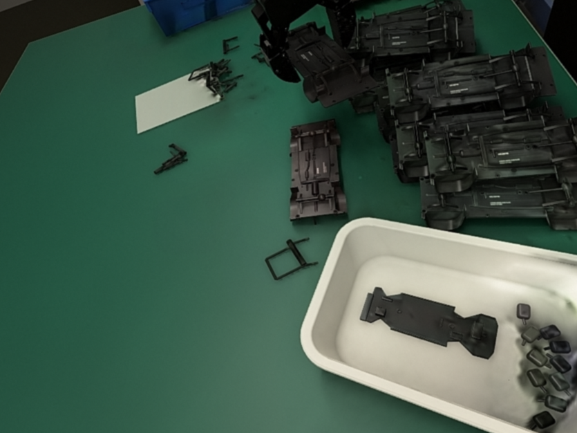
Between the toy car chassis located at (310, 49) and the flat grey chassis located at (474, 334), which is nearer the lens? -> the flat grey chassis
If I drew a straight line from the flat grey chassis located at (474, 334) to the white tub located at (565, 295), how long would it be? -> 0.10 metres
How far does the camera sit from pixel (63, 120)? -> 0.90 metres
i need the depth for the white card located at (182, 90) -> 0.85 metres
